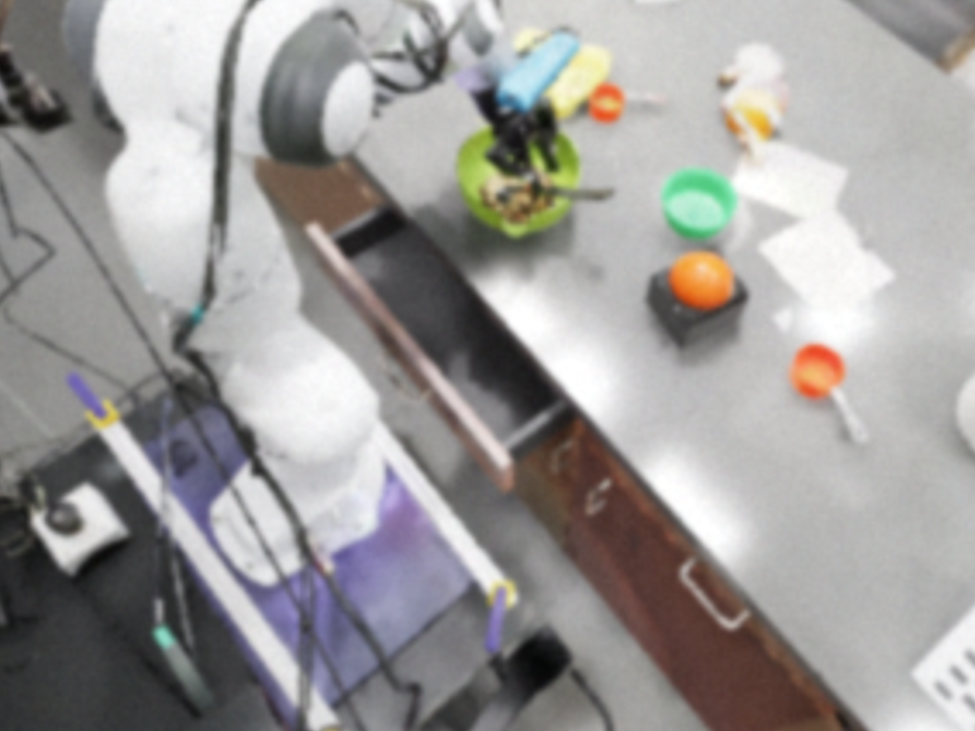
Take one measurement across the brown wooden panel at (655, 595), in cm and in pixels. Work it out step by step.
Physical size: about 51.0 cm
Opposite edges: (572, 500), (774, 730)
Size in pixels = sqrt((774 - 572)^2 + (730 - 500)^2) = 306 px
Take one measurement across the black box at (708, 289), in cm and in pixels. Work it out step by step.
Physical size: about 12.7 cm
Opposite edges: (660, 320), (736, 272)
Size in pixels = sqrt((736 - 660)^2 + (320 - 272)^2) = 90 px
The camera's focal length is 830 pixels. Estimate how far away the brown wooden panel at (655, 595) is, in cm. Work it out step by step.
Distance from the camera = focal length * physical size / size in pixels = 830 * 51.0 / 306 = 138.3 cm
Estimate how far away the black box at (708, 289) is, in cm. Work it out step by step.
Distance from the camera = focal length * physical size / size in pixels = 830 * 12.7 / 90 = 117.1 cm
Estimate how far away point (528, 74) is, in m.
1.020
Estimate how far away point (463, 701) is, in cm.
168.4
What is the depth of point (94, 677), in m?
0.997
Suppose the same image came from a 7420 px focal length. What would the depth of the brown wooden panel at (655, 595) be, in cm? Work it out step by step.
Distance from the camera = focal length * physical size / size in pixels = 7420 * 51.0 / 306 = 1236.7 cm
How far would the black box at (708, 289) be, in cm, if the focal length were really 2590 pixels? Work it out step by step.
Distance from the camera = focal length * physical size / size in pixels = 2590 * 12.7 / 90 = 365.5 cm
